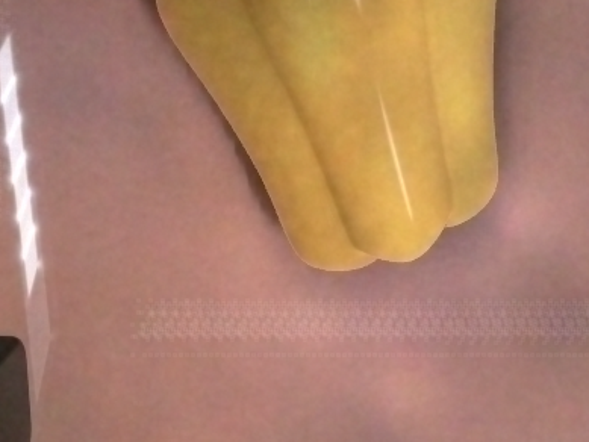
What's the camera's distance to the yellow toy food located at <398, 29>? About 6.8 inches from the camera.
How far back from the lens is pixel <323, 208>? It's about 7.4 inches away.
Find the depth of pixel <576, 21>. I'd estimate 7.6 inches.
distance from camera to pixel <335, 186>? It's roughly 7.3 inches from the lens.
